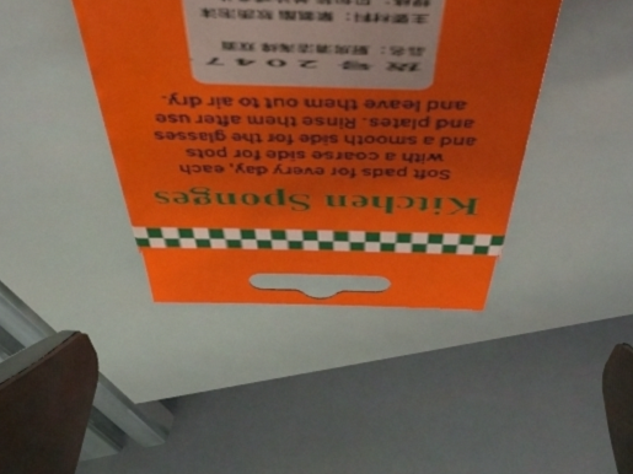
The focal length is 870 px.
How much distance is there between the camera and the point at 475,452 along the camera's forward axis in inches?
11.01

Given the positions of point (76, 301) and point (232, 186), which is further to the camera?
point (76, 301)

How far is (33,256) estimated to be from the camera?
24.4cm

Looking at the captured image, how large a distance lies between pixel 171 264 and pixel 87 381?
0.030 metres

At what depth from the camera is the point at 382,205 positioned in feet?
0.504

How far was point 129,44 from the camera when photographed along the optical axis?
12.9 cm

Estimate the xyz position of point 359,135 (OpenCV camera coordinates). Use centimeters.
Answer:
(0.7, -1.7, 14.1)

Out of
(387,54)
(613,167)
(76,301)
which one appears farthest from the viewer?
(76,301)

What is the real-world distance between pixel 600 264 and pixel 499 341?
0.233 feet

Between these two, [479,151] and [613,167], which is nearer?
[479,151]

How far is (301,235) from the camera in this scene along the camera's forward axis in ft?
0.528

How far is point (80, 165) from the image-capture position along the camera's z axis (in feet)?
0.705

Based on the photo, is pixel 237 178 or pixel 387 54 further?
pixel 237 178

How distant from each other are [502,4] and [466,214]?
4.5cm

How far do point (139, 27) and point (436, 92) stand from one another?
46 mm

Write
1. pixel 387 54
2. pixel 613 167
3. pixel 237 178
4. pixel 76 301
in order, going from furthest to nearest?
pixel 76 301 → pixel 613 167 → pixel 237 178 → pixel 387 54

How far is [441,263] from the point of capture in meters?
0.166

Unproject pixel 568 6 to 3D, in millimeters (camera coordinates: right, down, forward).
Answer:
(51, -47, 174)

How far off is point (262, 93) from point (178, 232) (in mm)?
38

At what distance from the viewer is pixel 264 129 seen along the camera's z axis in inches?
5.55

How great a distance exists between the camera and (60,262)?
0.245m

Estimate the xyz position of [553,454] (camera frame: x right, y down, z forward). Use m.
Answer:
(0.074, 0.068, 0.270)

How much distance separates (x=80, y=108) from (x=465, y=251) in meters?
0.096
